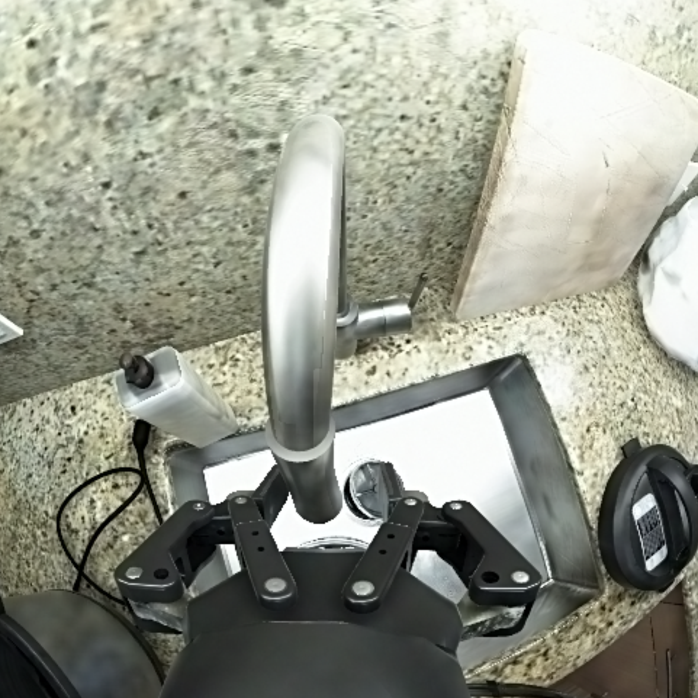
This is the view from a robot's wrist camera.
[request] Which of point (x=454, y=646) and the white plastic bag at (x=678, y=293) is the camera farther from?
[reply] The white plastic bag at (x=678, y=293).
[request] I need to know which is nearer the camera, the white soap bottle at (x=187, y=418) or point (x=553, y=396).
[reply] The white soap bottle at (x=187, y=418).
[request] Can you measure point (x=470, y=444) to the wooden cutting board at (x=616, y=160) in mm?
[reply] 481 millimeters.
